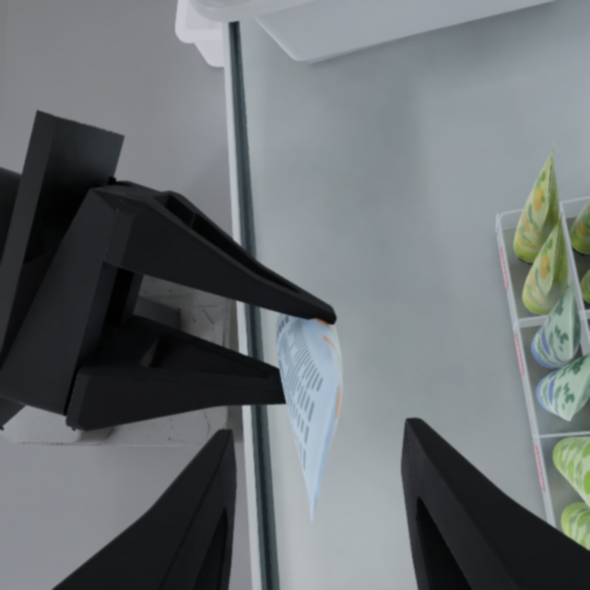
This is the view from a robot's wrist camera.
Q1. depth of the blueberry tube seen at [561, 324]
I need it in cm.
A1. 25.9

Q2. Which would the camera see as farther away: the small light blue tube seen at [316, 377] or the lemon tube seen at [543, 300]?
A2. lemon tube

Q3. Which has the larger distance to the camera, the spot at pixel [560, 519] or the spot at pixel [117, 285]?
A3. spot at pixel [560, 519]

Q4. Please report the distance between the lens and the spot at pixel [421, 506]. I need it in cm.
A4. 9.9

Q5. How far does the spot at pixel [412, 15] lie from the point of view of this shot, in cm?
A5. 39.4

Q6. Is the spot at pixel [203, 304] located more distant from the camera compared to the spot at pixel [509, 506]?
A6. yep

Q7. The small light blue tube seen at [316, 377] from the blueberry tube seen at [561, 324], distance, in cm?
A7. 17.0

Q8. Does the spot at pixel [157, 525] lie beyond 5 centimeters of the camera?
A8. yep

